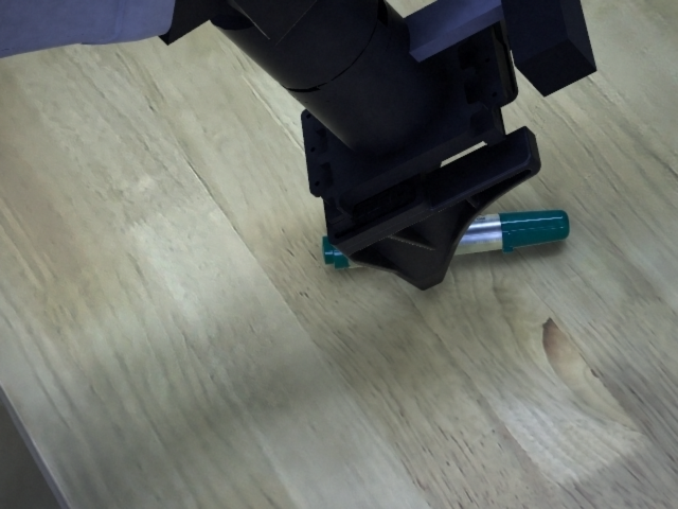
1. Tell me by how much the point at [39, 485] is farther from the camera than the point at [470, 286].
76.9 cm.
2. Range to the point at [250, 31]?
82.5 cm.
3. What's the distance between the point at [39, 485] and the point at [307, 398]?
84.9 cm.
